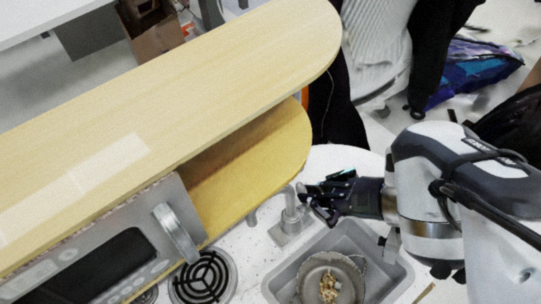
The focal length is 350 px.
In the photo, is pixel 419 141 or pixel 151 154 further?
pixel 419 141

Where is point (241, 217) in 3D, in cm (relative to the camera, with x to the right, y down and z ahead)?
(-4.1, 9.2, 49.4)

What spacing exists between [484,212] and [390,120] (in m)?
1.489

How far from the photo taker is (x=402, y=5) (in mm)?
991

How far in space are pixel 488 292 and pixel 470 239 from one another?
1.78 inches

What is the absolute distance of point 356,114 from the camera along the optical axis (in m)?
1.073

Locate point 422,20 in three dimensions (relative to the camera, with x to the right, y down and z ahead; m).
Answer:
(0.425, -0.367, 0.987)

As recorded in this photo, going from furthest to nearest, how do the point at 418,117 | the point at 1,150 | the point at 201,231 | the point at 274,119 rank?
the point at 418,117 → the point at 274,119 → the point at 201,231 → the point at 1,150

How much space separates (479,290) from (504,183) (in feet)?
0.261

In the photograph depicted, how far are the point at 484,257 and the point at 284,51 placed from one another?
0.965ft

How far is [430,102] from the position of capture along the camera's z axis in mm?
1622

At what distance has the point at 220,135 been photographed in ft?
1.157

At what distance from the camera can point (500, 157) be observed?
0.305m

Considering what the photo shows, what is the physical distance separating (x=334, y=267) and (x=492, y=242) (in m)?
0.536

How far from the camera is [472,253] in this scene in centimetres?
25.8

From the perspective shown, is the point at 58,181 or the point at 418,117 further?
the point at 418,117

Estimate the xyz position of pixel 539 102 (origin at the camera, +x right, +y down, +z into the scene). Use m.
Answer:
(0.819, -0.151, 1.073)

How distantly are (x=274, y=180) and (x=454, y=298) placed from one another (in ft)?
3.245

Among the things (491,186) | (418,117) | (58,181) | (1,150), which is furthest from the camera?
(418,117)

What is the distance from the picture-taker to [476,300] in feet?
0.792

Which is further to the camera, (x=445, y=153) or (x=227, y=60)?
(x=227, y=60)

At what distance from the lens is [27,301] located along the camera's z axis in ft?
1.096

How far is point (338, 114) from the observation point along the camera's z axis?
994mm
